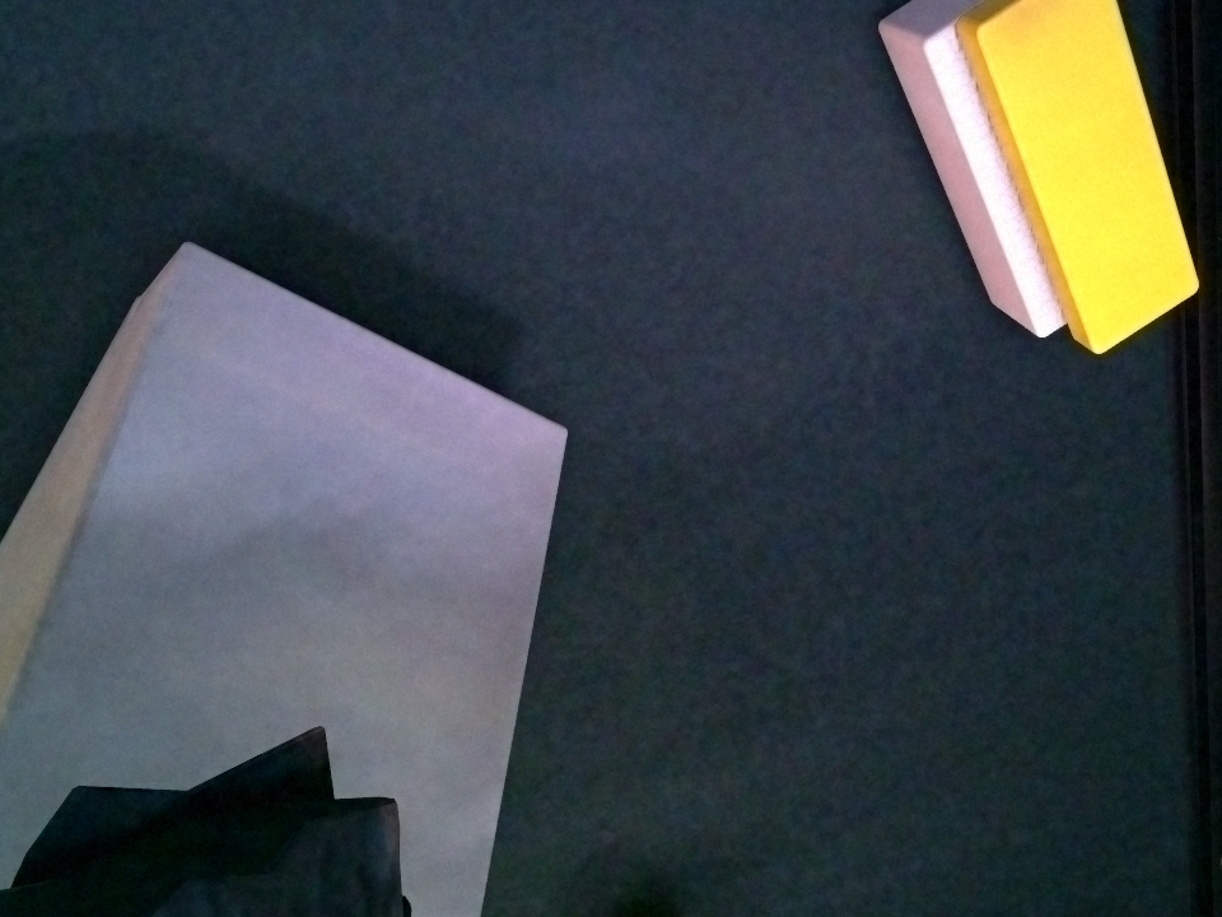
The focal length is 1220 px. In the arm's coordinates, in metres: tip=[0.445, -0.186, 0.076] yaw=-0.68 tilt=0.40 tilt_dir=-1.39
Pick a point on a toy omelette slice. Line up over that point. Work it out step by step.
Toy omelette slice: at (1143, 268)
Where the gripper would land: (457, 142)
Error right in the picture: about 0.129 m
Error up in the picture: about -0.027 m
Picture right, in the arm's axes = (cos(yaw), sin(yaw)) = (cos(-0.68), sin(-0.68)) = (0.778, -0.629)
Picture up, in the arm's axes = (-sin(yaw), cos(yaw)) = (0.629, 0.778)
Move = error right * picture right + error up * picture up = 0.129 * (0.778, -0.629) + (-0.027) * (0.629, 0.778) = (0.083, -0.102) m
New position = tip + move = (0.445, -0.186) + (0.083, -0.102) = (0.528, -0.288) m
Length of the move = sqrt(0.083^2 + (-0.102)^2) = 0.132 m
Lined up before the move (within 0.02 m)? 0.132 >= 0.02, so no
